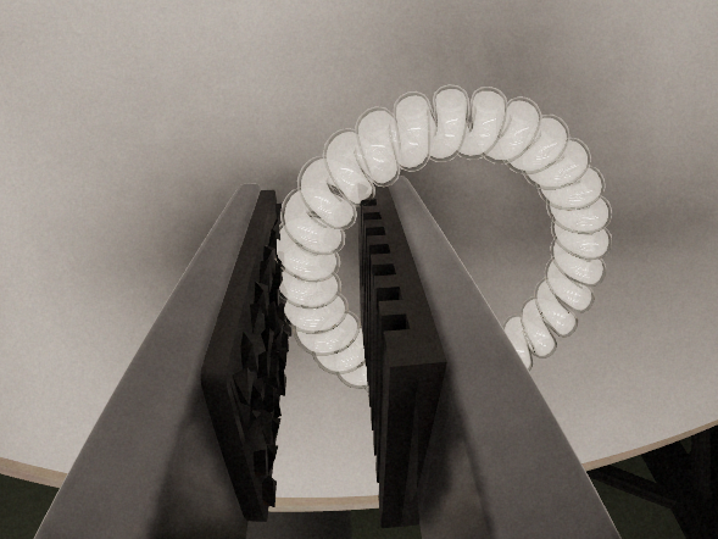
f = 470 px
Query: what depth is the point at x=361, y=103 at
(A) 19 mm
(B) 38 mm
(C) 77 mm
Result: (C)
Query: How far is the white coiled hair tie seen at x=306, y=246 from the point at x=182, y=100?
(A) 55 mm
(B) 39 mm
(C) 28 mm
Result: (B)
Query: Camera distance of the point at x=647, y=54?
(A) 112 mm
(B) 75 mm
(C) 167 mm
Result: (B)
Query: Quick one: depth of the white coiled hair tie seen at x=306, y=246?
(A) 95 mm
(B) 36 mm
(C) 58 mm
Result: (C)
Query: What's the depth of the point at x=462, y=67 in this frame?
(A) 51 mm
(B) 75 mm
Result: (B)
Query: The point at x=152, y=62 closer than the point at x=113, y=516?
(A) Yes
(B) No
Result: (B)
